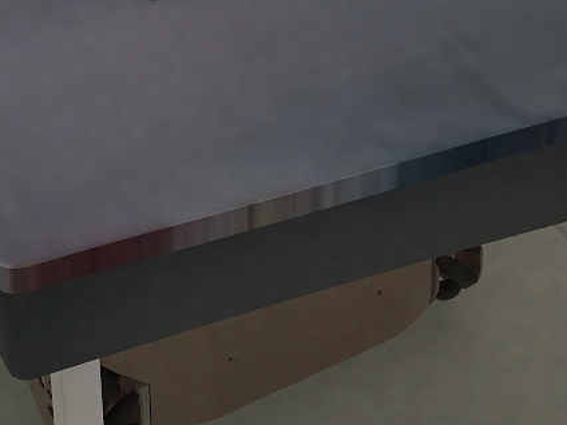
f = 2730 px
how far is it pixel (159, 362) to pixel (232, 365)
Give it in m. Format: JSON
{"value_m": 0.08}
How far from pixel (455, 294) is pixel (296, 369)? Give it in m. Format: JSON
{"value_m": 0.23}
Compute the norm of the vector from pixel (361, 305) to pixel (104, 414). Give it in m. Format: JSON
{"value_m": 0.29}
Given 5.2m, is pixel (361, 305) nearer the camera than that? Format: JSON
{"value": true}
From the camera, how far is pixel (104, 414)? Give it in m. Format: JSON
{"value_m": 2.85}
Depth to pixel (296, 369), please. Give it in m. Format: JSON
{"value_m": 2.83}
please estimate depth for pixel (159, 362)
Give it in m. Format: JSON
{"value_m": 2.73}
